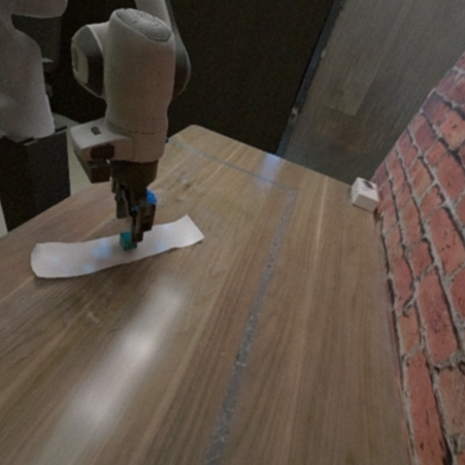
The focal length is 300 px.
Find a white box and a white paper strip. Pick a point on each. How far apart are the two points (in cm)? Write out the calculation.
White box: at (370, 200), depth ≈ 95.6 cm
White paper strip: at (55, 262), depth ≈ 51.0 cm
Gap in the image plane ≈ 76.3 cm
Depth gap = 95.6 - 51.0 = 44.6 cm
Straight-line distance = √(gap in the image plane² + depth gap²) = √(76.3² + 44.6²) = 88.4 cm
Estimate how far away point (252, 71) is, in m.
2.093
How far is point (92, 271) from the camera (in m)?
0.523
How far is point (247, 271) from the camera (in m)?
0.622
